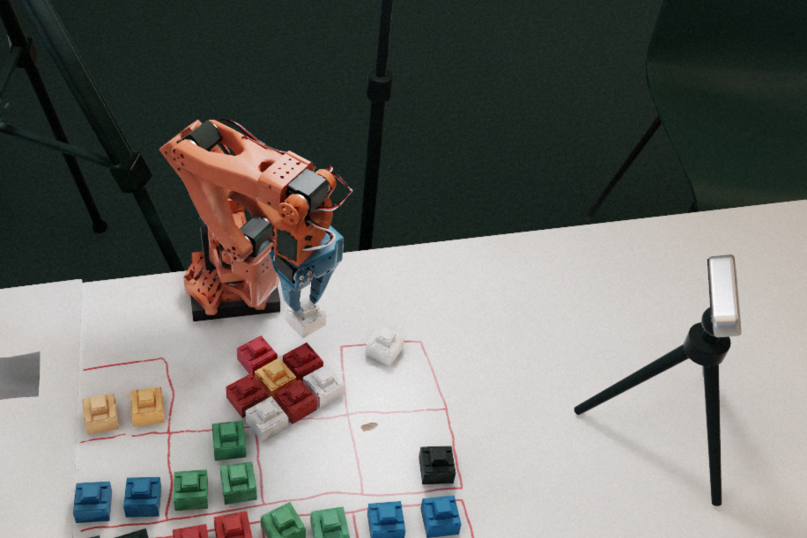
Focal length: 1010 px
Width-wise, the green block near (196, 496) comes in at 0.032 meters.
